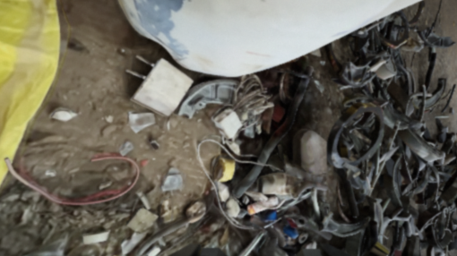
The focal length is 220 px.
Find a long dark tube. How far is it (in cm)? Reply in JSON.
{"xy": [293, 107], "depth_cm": 40.8}
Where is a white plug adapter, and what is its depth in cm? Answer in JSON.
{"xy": [166, 90], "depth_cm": 27.9}
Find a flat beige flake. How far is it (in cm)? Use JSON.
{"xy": [140, 219], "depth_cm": 29.3}
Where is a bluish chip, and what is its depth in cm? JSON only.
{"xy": [176, 178], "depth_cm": 31.4}
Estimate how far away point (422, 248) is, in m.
0.746
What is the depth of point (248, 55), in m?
0.216
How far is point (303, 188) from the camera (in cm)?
35.3
